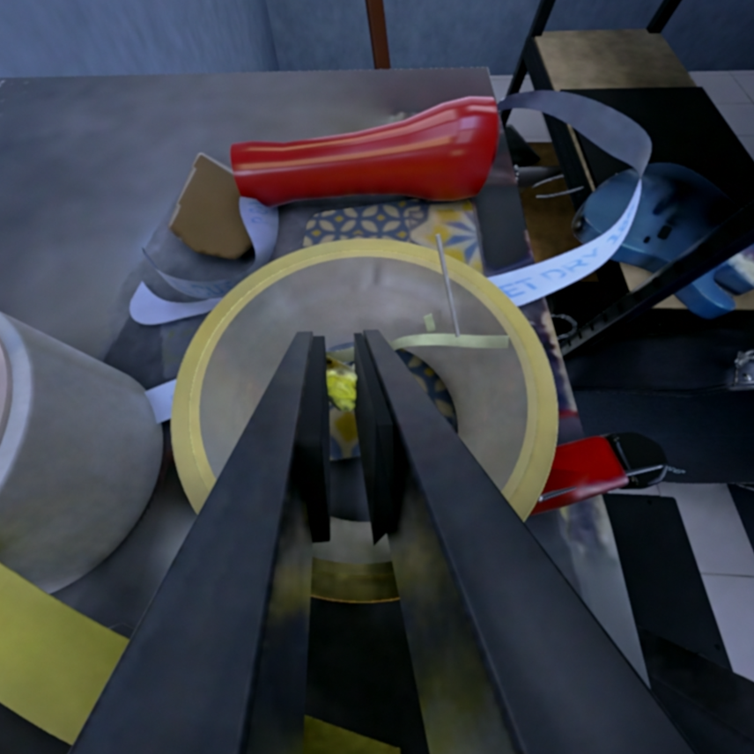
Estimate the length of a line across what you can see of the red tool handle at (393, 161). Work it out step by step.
Real size: about 12.7 cm
Edge pixels: (239, 192), (498, 141)
Size in pixels = sqrt((498 - 239)^2 + (192 - 141)^2) = 264 px
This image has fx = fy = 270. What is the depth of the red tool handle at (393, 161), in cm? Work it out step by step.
Distance = focal length * real size / size in pixels = 270 * 12.7 / 264 = 13.0 cm
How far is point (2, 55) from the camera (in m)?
0.44
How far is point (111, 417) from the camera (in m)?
0.09
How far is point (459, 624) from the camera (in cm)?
1.8
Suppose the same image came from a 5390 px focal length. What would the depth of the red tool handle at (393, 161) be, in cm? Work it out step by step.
Distance = focal length * real size / size in pixels = 5390 * 12.7 / 264 = 259.3 cm
